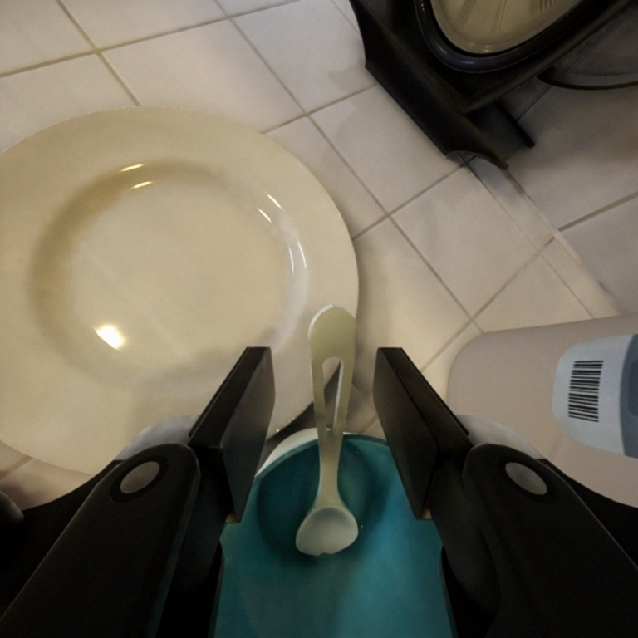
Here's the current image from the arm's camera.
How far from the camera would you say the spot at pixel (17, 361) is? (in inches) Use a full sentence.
From the viewpoint of this photo, the spot at pixel (17, 361) is 4.1 in away.

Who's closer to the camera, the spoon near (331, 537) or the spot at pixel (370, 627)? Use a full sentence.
Of the spot at pixel (370, 627) and the spoon near (331, 537), the one nearer the lens is the spot at pixel (370, 627).

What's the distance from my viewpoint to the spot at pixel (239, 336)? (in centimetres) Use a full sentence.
The spot at pixel (239, 336) is at a depth of 13.6 cm.

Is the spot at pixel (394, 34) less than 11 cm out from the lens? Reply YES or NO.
NO.

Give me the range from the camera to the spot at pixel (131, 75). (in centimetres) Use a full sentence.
The spot at pixel (131, 75) appears at a camera distance of 16.3 cm.

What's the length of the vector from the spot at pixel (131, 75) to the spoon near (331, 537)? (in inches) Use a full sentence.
The vector from the spot at pixel (131, 75) to the spoon near (331, 537) has a length of 13.4 in.

